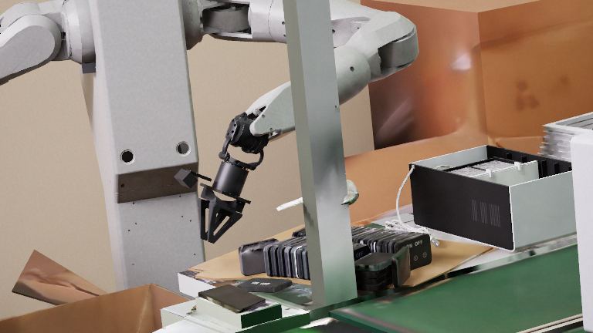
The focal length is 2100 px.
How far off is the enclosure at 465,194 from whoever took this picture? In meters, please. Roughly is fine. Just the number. 4.1
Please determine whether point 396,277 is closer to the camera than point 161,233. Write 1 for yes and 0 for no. 1
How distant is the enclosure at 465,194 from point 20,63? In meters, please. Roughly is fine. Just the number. 1.0
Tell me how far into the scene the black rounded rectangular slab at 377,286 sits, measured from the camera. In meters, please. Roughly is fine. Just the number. 3.9
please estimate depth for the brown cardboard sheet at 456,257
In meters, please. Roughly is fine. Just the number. 4.0
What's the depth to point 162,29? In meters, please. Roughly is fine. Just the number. 4.4
